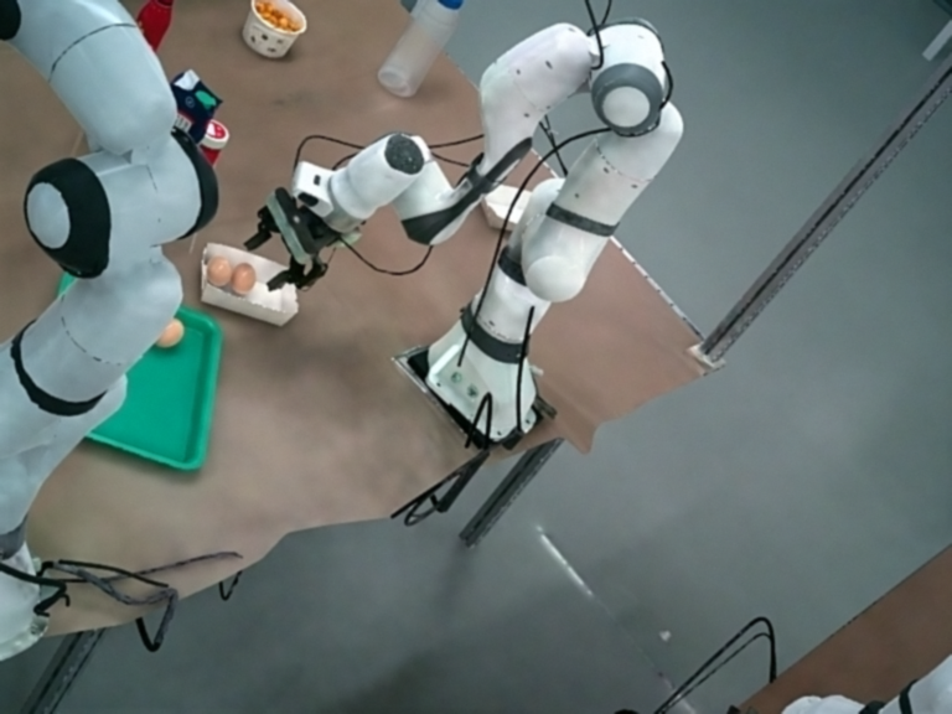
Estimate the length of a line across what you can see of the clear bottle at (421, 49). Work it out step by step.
Physical size ≈ 8.5 cm
Edge pixels: (399, 36), (436, 57)
Size in the image = sqrt((436 - 399)^2 + (57 - 36)^2) = 43 px
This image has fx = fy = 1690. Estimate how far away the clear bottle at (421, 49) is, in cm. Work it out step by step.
Distance from the camera = focal length * physical size / size in the image = 1690 * 8.5 / 43 = 334.1 cm
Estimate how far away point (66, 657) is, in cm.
264.3
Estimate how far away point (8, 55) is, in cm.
293.6
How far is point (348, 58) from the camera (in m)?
3.469
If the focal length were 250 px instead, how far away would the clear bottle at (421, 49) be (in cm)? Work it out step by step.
Distance from the camera = focal length * physical size / size in the image = 250 * 8.5 / 43 = 49.4 cm
